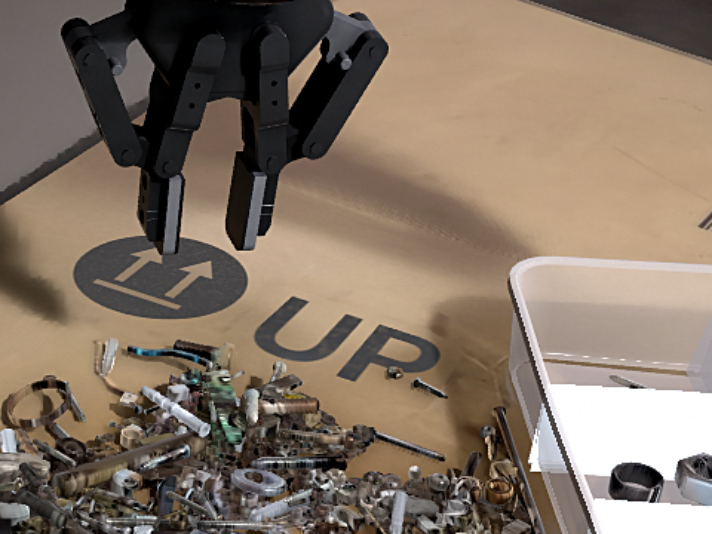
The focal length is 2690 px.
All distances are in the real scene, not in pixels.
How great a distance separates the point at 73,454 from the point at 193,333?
5.38 inches

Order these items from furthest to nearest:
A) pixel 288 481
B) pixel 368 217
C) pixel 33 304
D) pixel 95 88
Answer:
pixel 368 217
pixel 33 304
pixel 288 481
pixel 95 88

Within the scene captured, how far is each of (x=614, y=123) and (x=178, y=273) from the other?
326mm

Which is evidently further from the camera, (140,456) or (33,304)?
(33,304)

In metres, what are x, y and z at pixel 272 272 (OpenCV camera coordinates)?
(-0.040, 0.002, 1.285)

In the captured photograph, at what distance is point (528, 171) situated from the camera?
1424 millimetres

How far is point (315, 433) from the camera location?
115.2 cm

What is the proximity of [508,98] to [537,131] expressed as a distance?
0.126ft

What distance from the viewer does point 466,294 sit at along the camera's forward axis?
129.2 centimetres

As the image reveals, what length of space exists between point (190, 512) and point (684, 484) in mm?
214

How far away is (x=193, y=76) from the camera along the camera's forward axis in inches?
41.90

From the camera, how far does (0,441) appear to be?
3.645ft

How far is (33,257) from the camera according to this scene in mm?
1266

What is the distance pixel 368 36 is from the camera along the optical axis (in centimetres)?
109.1

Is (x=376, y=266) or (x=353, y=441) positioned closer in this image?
(x=353, y=441)

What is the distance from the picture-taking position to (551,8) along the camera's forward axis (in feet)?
5.308

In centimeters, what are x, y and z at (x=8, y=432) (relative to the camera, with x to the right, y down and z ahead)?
(-14.4, 6.9, 111.5)

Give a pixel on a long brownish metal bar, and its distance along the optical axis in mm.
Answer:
[70, 481], 1086 mm
